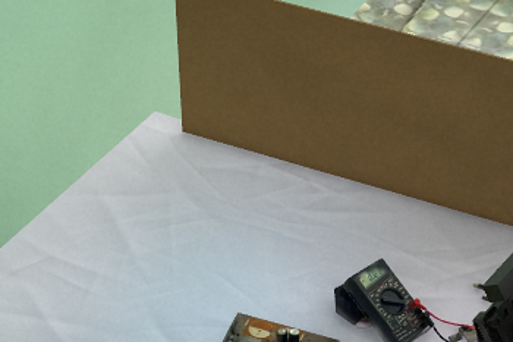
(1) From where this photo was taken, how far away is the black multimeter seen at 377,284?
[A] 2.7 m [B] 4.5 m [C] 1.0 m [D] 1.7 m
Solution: [A] 2.7 m
